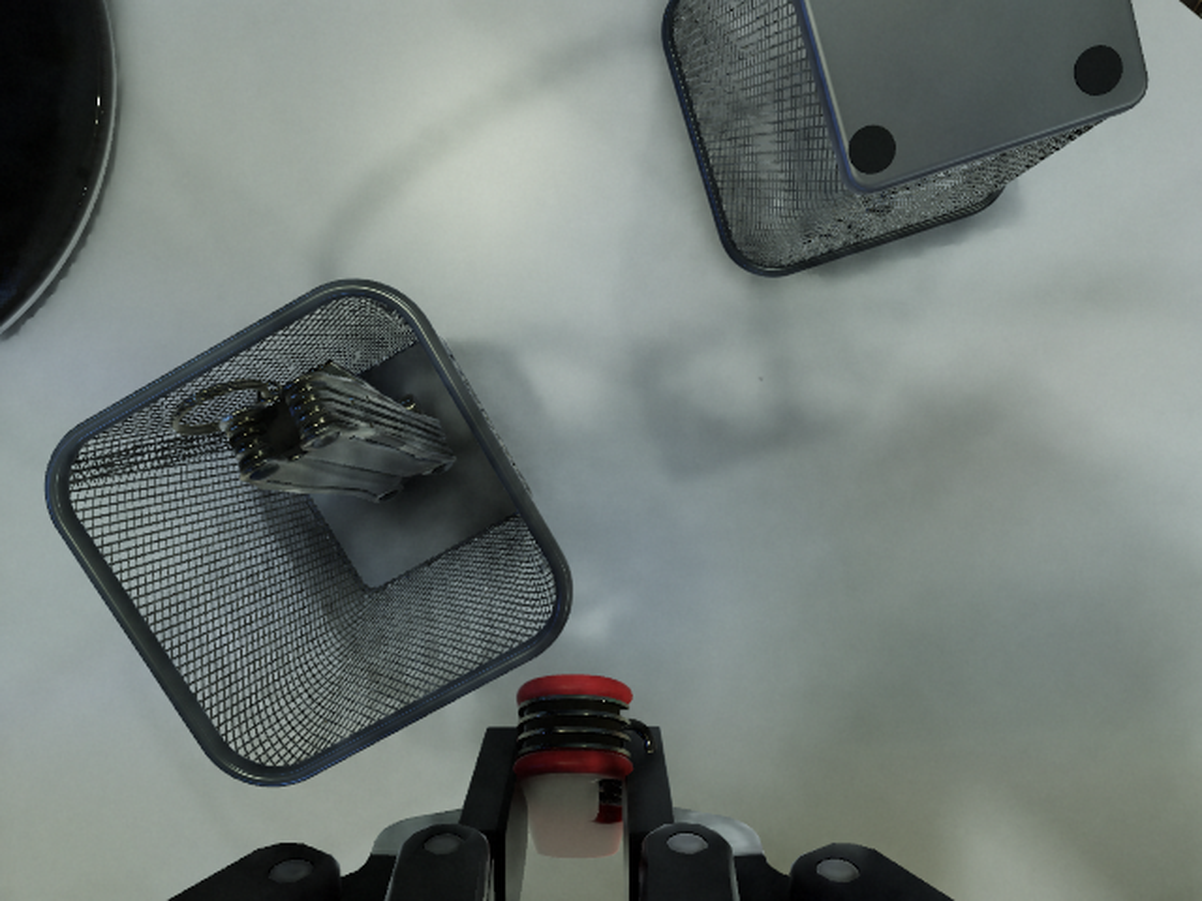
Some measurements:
1. Say which is nearer to the lens: the gray mesh pen holder near column 355, row 522 or the red pocket knife near column 581, row 725.
red pocket knife
2. What width must the gripper clear to close on the gray mesh pen holder near column 355, row 522 in cm?
9.9
